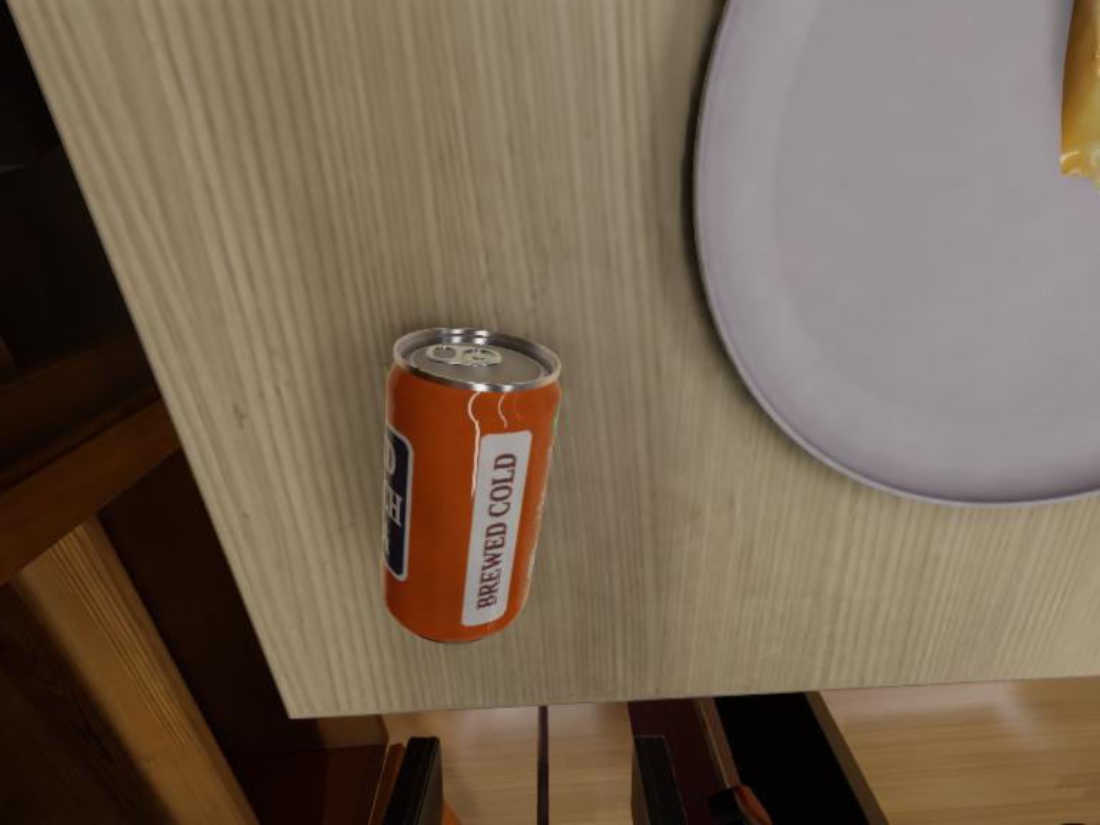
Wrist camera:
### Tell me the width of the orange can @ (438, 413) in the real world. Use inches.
around 2.1 in

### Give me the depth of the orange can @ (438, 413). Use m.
around 0.157 m

